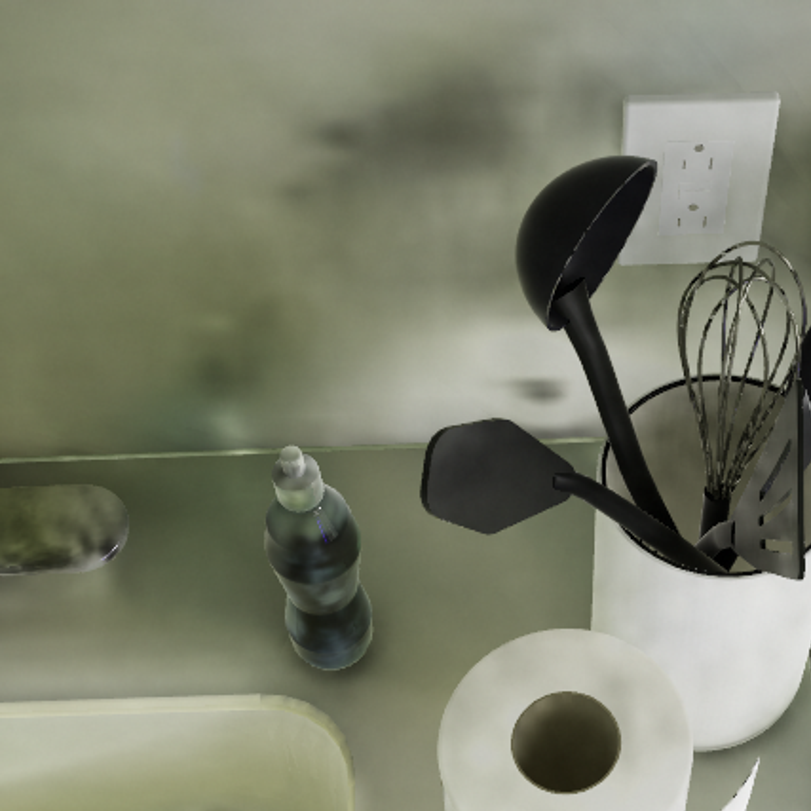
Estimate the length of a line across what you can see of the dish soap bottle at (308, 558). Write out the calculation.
Actual size ≈ 4.5 cm
Edges: (269, 564), (360, 551)
Apparent size = √((360 − 269)² + (564 − 551)²) = 92 px
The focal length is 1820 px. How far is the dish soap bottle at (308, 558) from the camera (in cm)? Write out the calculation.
Depth = focal length × actual size ÷ apparent size = 1820 × 4.5 ÷ 92 = 89.0 cm
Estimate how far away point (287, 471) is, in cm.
84.0
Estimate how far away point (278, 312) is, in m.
0.956
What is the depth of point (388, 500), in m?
1.044
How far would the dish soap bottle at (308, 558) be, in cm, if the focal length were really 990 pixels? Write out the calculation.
Depth = focal length × actual size ÷ apparent size = 990 × 4.5 ÷ 92 = 48.4 cm
